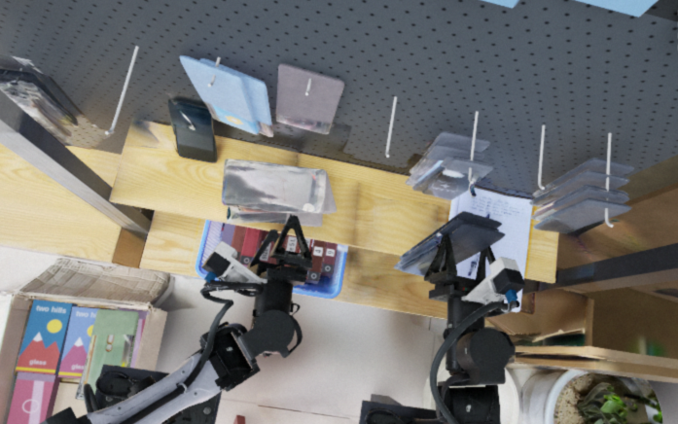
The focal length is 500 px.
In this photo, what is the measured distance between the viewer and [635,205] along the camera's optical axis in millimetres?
944

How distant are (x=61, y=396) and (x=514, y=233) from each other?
1197 millimetres

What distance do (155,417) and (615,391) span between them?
1161 mm

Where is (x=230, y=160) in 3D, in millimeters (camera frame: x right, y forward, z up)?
(-203, 981, 97)

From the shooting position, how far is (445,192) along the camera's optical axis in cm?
88.4

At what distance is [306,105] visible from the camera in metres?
0.828

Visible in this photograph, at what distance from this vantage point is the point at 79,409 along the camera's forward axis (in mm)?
1338

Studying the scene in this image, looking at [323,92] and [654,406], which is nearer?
[323,92]

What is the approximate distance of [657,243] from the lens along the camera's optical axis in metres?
1.105

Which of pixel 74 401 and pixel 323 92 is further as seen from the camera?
pixel 74 401

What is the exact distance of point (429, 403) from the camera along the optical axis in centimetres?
133.5

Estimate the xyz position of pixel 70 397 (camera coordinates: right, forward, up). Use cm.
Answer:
(-67.9, 134.3, -47.5)

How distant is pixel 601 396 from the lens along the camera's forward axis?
3.738 ft

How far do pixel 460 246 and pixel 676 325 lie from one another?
1.199 meters

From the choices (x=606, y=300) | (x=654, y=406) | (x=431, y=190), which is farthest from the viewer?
(x=606, y=300)

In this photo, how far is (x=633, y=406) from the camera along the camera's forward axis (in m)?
1.258

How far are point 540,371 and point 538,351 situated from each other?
44.5 centimetres
